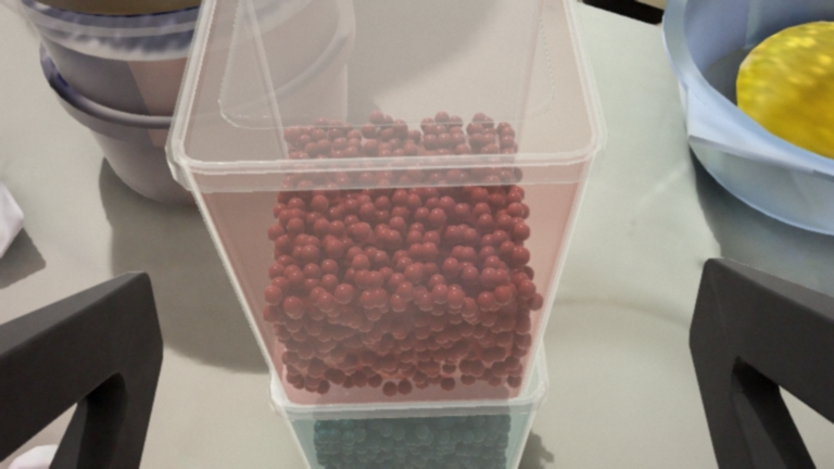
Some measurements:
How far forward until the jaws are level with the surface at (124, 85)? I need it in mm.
120 millimetres.
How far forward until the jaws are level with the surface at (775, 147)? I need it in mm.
106 millimetres.
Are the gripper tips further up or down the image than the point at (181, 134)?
Down.
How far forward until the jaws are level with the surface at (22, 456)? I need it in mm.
48 millimetres.
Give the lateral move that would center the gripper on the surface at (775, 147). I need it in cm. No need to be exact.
Right by 9 centimetres.
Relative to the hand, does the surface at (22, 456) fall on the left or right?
Left.
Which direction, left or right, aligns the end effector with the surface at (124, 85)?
Left.
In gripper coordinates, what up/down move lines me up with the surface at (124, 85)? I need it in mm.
Down by 13 millimetres.
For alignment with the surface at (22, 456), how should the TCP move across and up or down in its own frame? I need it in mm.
Left by 95 millimetres; down by 79 millimetres.
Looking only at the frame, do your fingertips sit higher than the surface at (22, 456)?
Yes.
